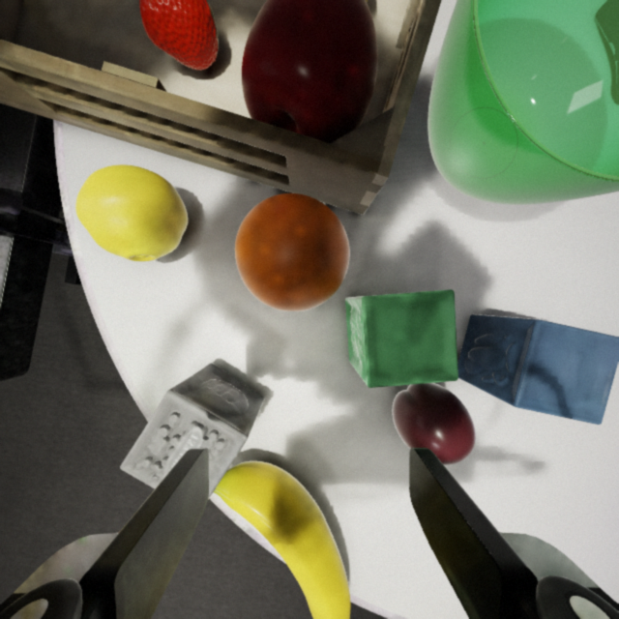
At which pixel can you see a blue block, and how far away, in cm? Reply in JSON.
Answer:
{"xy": [578, 360], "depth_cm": 12.7}

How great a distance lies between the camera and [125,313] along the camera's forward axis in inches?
6.75

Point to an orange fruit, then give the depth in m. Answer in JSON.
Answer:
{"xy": [291, 246], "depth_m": 0.101}

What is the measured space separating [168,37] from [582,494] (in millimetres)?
477

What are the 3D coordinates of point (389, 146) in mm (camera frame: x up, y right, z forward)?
(92, 45, 118)

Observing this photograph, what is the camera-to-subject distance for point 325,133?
0.384ft

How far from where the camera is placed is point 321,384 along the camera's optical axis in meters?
0.177

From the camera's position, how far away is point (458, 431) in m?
0.130

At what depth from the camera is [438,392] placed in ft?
0.473

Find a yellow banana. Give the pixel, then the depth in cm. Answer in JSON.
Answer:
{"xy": [296, 526], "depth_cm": 14.4}

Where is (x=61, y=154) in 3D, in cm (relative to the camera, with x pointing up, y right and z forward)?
(12.3, -19.6, 16.5)

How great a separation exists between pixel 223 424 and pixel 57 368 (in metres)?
1.830

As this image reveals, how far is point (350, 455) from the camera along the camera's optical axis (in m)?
0.180

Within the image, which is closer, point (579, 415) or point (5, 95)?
point (579, 415)

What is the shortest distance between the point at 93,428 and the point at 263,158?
1.866 metres

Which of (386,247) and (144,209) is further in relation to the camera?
(386,247)

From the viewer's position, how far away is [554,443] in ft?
0.599

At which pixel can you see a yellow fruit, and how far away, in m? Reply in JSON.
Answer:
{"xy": [137, 231], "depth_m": 0.125}

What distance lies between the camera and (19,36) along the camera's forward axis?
0.158 meters

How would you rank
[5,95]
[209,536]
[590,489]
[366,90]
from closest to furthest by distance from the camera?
[366,90] < [5,95] < [590,489] < [209,536]

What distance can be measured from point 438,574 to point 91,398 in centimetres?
178.4

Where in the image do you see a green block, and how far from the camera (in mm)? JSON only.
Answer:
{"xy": [424, 350], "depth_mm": 124}
